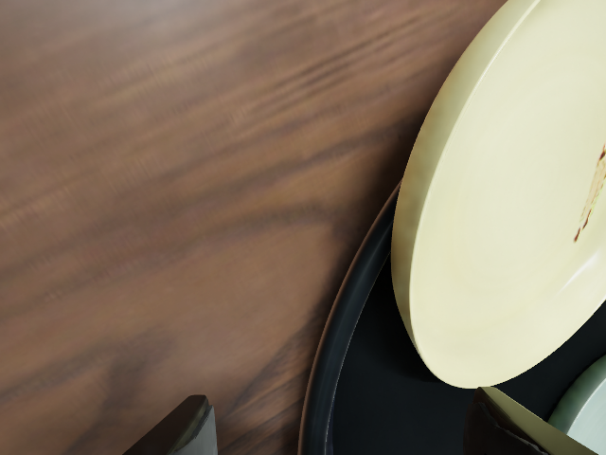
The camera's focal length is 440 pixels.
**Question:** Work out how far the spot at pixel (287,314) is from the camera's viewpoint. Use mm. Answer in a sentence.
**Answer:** From the look of it, the spot at pixel (287,314) is 175 millimeters from the camera.

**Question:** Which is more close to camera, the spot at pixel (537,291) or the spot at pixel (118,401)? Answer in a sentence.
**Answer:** Measured from the camera, the closer of the spot at pixel (537,291) and the spot at pixel (118,401) is the spot at pixel (118,401).

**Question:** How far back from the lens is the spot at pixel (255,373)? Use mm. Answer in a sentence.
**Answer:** Along the camera's viewing axis, the spot at pixel (255,373) is 176 millimeters out.

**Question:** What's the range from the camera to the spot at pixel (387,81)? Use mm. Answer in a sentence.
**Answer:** The picture puts the spot at pixel (387,81) at a depth of 167 millimeters.

